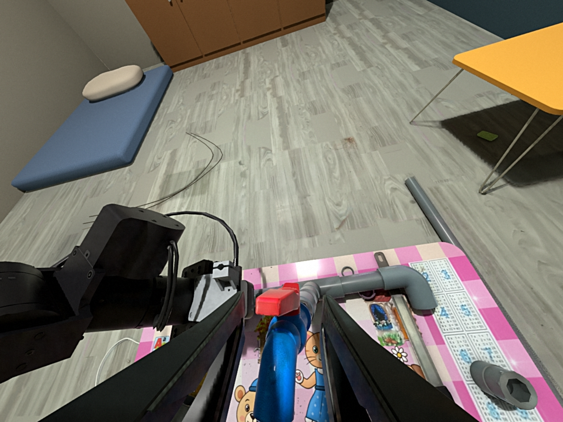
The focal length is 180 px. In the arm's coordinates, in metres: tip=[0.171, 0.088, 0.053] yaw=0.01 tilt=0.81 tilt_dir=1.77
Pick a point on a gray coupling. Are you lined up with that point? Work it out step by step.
Gray coupling: pixel (514, 392)
Where the gripper would land if lowered vertically: (293, 306)
Gap right in the picture ≈ 0.218 m
Gap up in the picture ≈ -0.071 m
Picture right, in the arm's axes = (cos(yaw), sin(yaw)) = (cos(0.01), sin(0.01)) = (1.000, 0.010)
Picture up, in the arm's axes = (-sin(yaw), cos(yaw)) = (-0.010, 1.000)
Move = gap right * picture right + gap up * picture up = 0.218 * (1.000, 0.010) + (-0.071) * (-0.010, 1.000) = (0.219, -0.069) m
New position = tip + move = (0.171, 0.088) + (0.219, -0.069) = (0.390, 0.019) m
Distance to move = sqrt(0.219^2 + (-0.069)^2) = 0.230 m
Lined up (within 0.02 m)? 0.230 >= 0.02, so no
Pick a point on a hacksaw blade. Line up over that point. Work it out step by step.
Hacksaw blade: pixel (405, 314)
Where the gripper would land if lowered vertically: (293, 306)
Gap right in the picture ≈ 0.137 m
Gap up in the picture ≈ 0.001 m
Picture right, in the arm's axes = (cos(yaw), sin(yaw)) = (cos(0.01), sin(0.01)) = (1.000, 0.010)
Picture up, in the arm's axes = (-sin(yaw), cos(yaw)) = (-0.010, 1.000)
Move = gap right * picture right + gap up * picture up = 0.137 * (1.000, 0.010) + 0.001 * (-0.010, 1.000) = (0.137, 0.002) m
New position = tip + move = (0.171, 0.088) + (0.137, 0.002) = (0.308, 0.090) m
Distance to move = sqrt(0.137^2 + 0.002^2) = 0.137 m
Lined up to begin with (within 0.02 m)? 0.137 >= 0.02, so no
